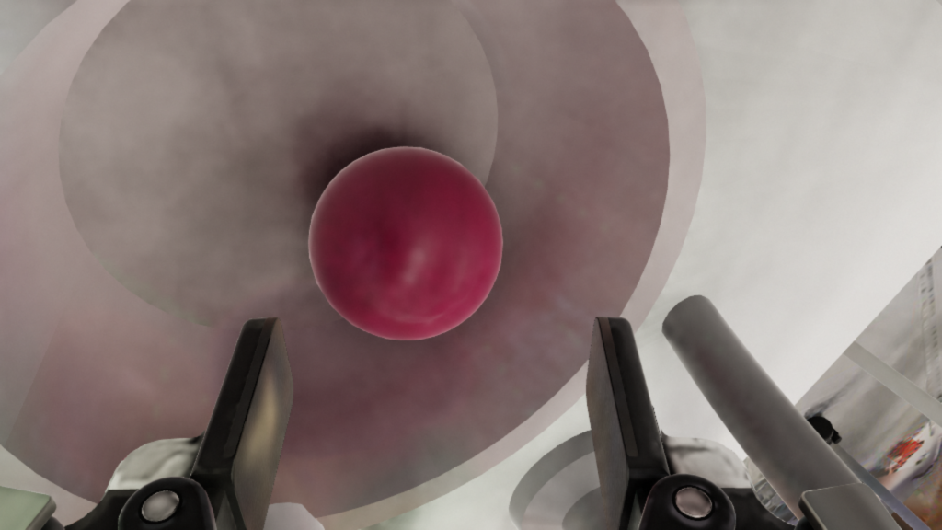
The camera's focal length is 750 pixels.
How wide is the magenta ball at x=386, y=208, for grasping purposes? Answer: 4.7 cm
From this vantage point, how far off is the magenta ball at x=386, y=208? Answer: 17.0 cm
